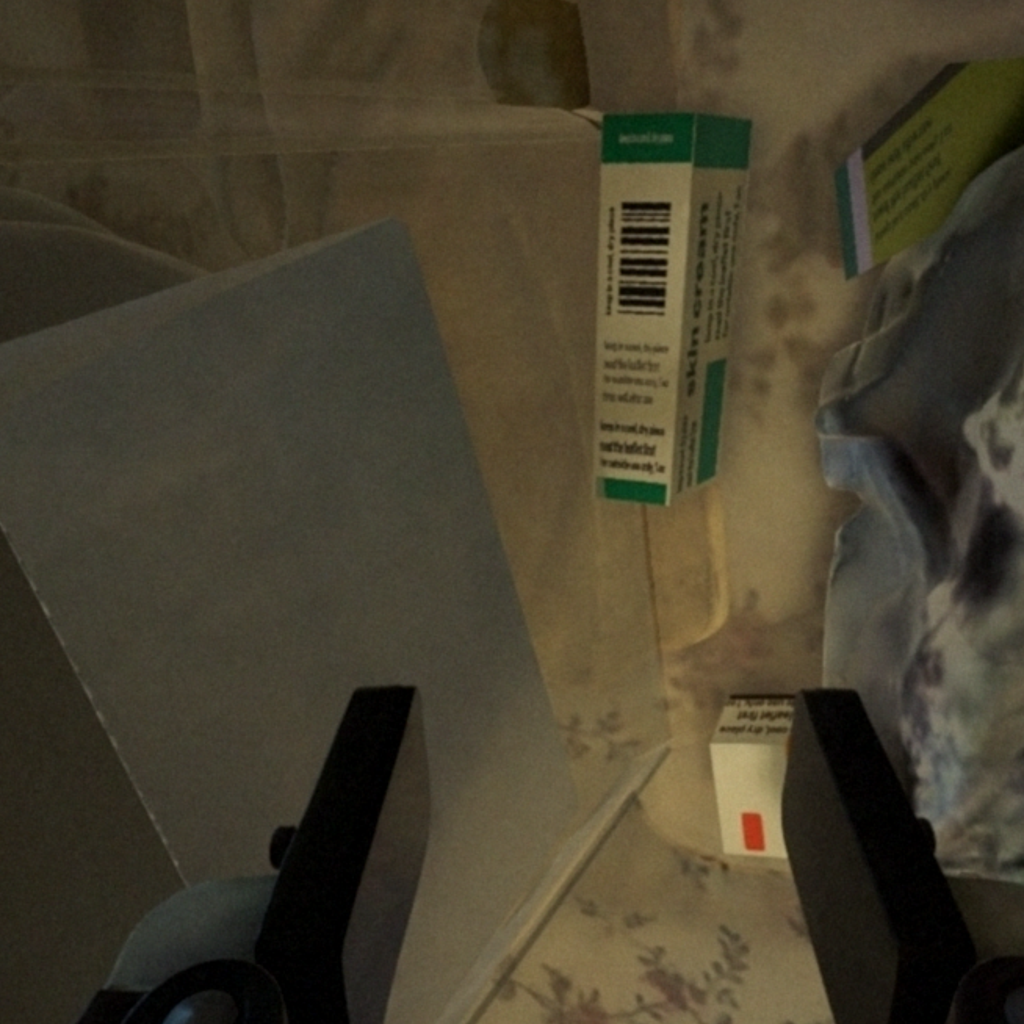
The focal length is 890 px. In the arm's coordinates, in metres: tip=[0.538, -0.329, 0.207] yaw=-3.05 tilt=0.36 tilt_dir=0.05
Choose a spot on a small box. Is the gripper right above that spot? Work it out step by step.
Small box: pixel (645, 342)
Where the gripper would land: (803, 381)
Offset right in the picture ≈ -0.039 m
Offset up in the picture ≈ 0.016 m
Picture right, in the arm's axes = (cos(yaw), sin(yaw)) = (cos(-3.05), sin(-3.05)) = (-0.996, -0.091)
Picture up, in the arm's axes = (-sin(yaw), cos(yaw)) = (0.091, -0.996)
Move = offset right × picture right + offset up × picture up = -0.039 × (-0.996, -0.091) + 0.016 × (0.091, -0.996) = (0.040, -0.012) m
Target = tip + move = (0.538, -0.329) + (0.040, -0.012) = (0.578, -0.341) m
Length of the move = √(0.040² + (-0.012)²) = 0.042 m
Lined up (within 0.02 m)? 0.042 ≥ 0.02, so no
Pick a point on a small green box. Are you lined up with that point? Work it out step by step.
Small green box: pixel (874, 209)
Where the gripper would land: (803, 381)
Offset right in the picture ≈ 0.016 m
Offset up in the picture ≈ 0.051 m
Picture right, in the arm's axes = (cos(yaw), sin(yaw)) = (cos(-3.05), sin(-3.05)) = (-0.996, -0.091)
Picture up, in the arm's axes = (-sin(yaw), cos(yaw)) = (0.091, -0.996)
Move = offset right × picture right + offset up × picture up = 0.016 × (-0.996, -0.091) + 0.051 × (0.091, -0.996) = (-0.011, -0.052) m
Target = tip + move = (0.538, -0.329) + (-0.011, -0.052) = (0.527, -0.381) m
Length of the move = √((-0.011)² + (-0.052)²) = 0.053 m
Lined up (within 0.02 m)? 0.053 ≥ 0.02, so no
